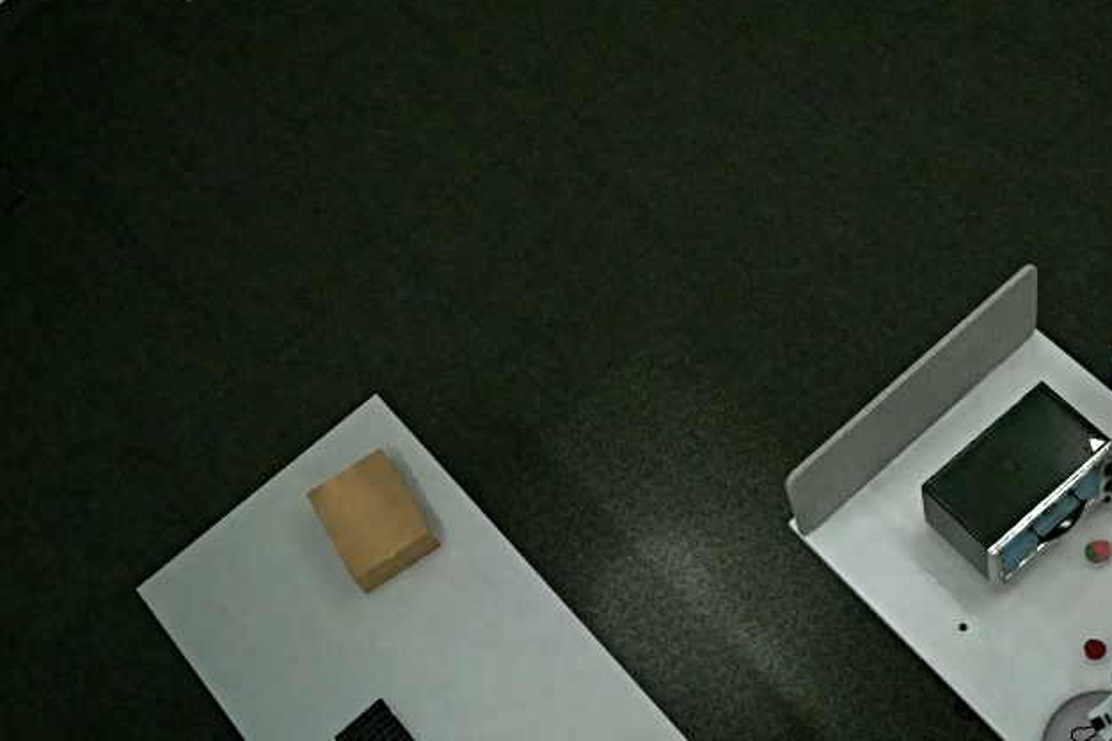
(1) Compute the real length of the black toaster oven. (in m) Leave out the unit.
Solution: 0.41
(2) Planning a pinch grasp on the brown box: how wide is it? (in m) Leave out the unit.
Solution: 0.20
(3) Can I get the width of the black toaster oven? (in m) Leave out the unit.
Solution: 0.28
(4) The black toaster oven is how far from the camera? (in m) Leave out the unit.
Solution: 3.58
